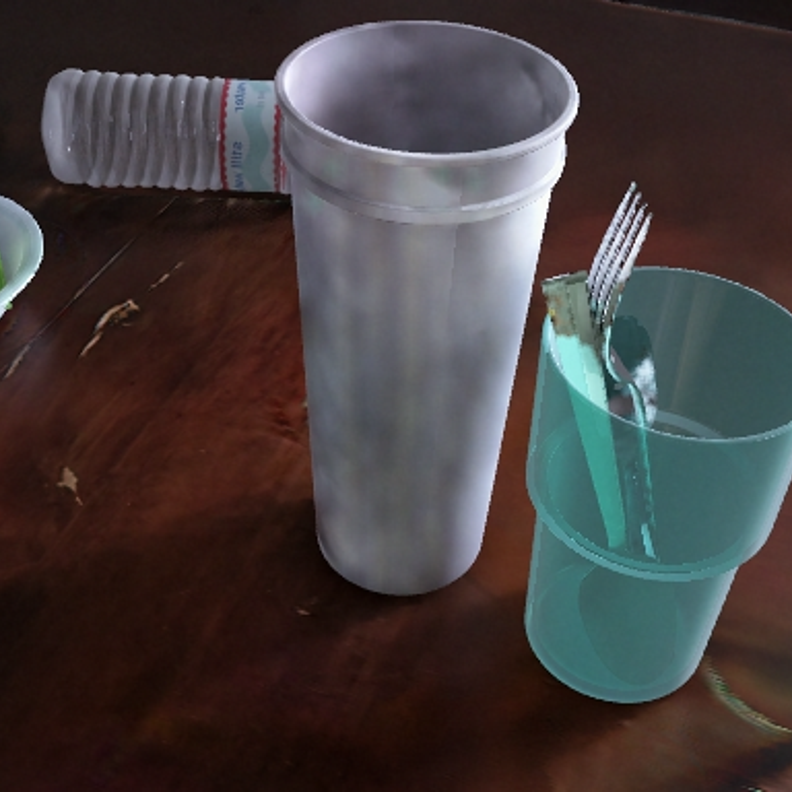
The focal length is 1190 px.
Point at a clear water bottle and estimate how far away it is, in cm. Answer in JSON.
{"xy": [157, 149], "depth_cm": 64.7}
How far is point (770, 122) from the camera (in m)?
0.777
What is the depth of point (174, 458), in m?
0.520
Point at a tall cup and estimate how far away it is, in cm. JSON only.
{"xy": [388, 232], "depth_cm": 34.7}
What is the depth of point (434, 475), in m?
0.418
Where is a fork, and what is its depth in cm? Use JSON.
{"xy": [605, 302], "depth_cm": 35.6}
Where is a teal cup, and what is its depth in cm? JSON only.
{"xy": [613, 500], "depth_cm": 35.7}
